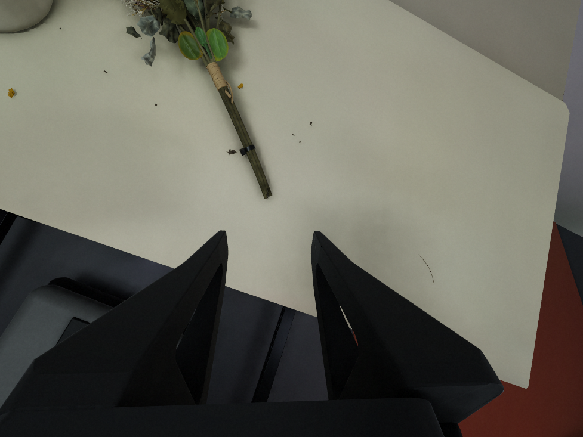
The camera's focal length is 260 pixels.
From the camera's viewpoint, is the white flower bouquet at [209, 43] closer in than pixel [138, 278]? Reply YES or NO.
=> YES
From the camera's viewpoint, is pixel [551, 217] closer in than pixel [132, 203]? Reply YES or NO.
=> NO
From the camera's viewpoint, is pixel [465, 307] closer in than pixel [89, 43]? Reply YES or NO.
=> NO
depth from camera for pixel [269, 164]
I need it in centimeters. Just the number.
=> 25.6
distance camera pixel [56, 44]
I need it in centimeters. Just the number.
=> 22.2
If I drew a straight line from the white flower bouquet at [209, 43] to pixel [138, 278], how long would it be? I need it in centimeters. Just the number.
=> 90.5
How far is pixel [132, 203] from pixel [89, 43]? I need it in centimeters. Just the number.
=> 15.4
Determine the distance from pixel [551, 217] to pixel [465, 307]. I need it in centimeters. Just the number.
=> 18.1
